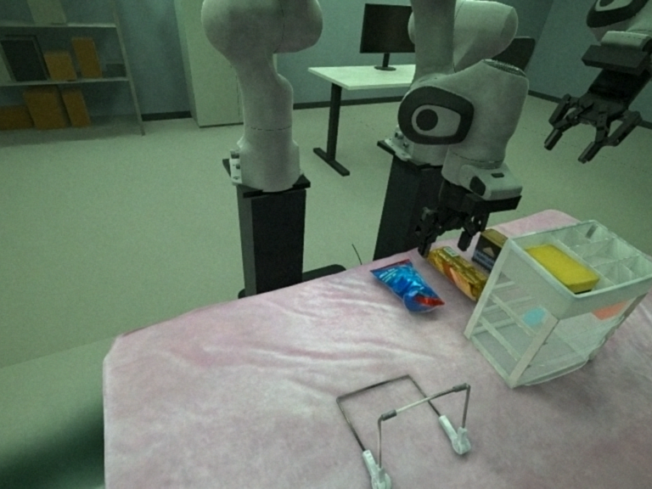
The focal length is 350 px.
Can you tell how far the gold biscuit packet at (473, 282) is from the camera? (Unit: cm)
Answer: roughly 81.4 centimeters
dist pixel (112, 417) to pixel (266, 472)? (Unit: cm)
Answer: roughly 26.3 centimeters
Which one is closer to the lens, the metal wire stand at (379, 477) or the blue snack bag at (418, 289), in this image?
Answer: the metal wire stand
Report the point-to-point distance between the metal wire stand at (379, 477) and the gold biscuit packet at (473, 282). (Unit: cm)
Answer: roughly 48.4 centimeters
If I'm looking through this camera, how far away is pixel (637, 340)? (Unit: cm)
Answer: roughly 77.2 centimeters
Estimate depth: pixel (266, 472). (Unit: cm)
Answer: roughly 50.3 centimeters
